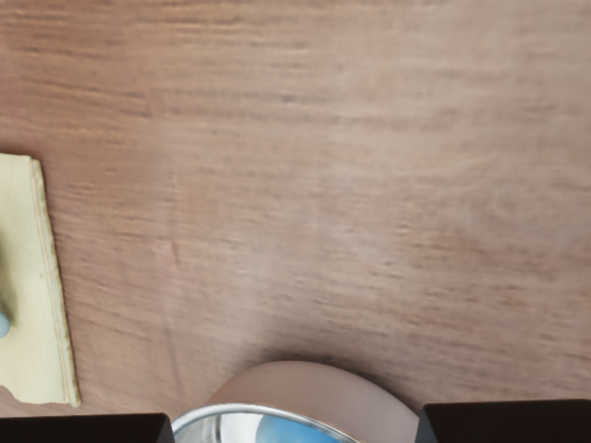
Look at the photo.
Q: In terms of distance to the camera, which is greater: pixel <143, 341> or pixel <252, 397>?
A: Pixel <143, 341> is further.
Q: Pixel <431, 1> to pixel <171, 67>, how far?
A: Around 0.070 metres, point to point.
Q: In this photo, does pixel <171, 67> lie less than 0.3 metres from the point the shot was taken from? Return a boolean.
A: true
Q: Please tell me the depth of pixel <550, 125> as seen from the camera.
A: Roughly 0.106 metres.
